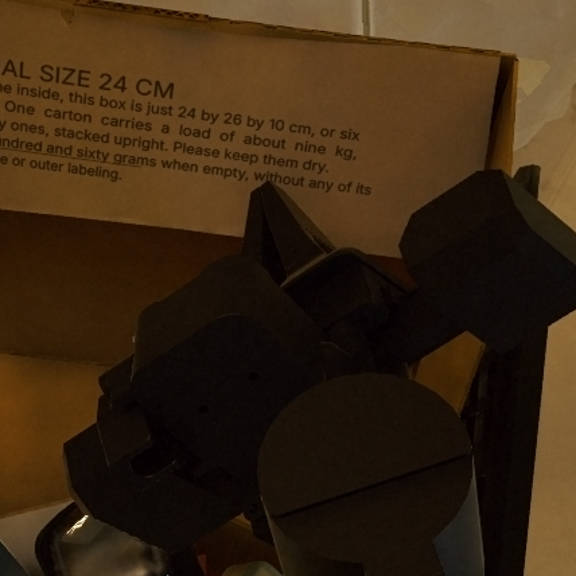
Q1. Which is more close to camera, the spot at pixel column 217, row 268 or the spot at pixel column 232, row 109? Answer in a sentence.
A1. Depth-wise, of the spot at pixel column 217, row 268 and the spot at pixel column 232, row 109, the nearer is the spot at pixel column 217, row 268.

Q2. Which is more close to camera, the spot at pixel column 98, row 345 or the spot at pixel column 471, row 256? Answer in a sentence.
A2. Depth-wise, of the spot at pixel column 98, row 345 and the spot at pixel column 471, row 256, the nearer is the spot at pixel column 471, row 256.

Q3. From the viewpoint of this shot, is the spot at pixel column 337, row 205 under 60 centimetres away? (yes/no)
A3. No.

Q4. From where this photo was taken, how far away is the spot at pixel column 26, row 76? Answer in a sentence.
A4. The camera's distance to the spot at pixel column 26, row 76 comes out to 72.0 centimetres.

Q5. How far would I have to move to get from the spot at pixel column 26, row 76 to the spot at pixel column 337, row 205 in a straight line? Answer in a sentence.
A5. The real-world distance between the spot at pixel column 26, row 76 and the spot at pixel column 337, row 205 is approximately 12.9 centimetres.

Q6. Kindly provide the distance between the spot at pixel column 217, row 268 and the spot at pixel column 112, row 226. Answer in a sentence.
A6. Measured in 3D, the distance from the spot at pixel column 217, row 268 to the spot at pixel column 112, row 226 is 22.9 centimetres.

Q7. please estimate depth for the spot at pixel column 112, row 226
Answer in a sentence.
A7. From the lens, the spot at pixel column 112, row 226 is about 80.6 centimetres away.

